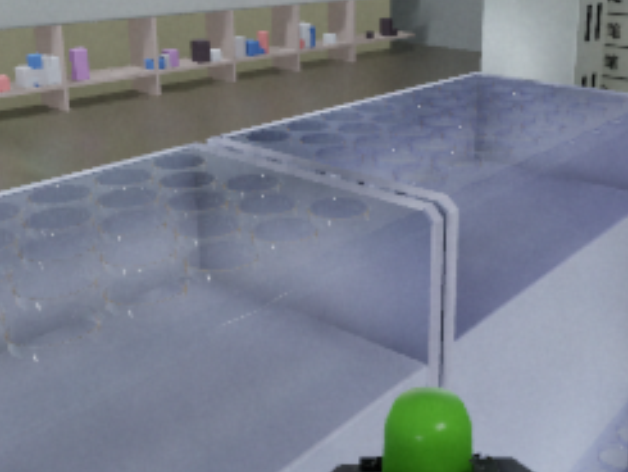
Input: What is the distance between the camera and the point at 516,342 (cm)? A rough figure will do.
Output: Roughly 22 cm.
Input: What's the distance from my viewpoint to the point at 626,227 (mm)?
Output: Roughly 266 mm.
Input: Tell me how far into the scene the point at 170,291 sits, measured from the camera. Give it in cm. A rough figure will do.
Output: About 22 cm.
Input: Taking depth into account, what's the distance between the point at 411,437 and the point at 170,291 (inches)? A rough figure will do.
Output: About 6 in, straight-line.
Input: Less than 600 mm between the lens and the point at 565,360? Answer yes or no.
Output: Yes
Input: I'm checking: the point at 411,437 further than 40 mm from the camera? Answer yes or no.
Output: Yes
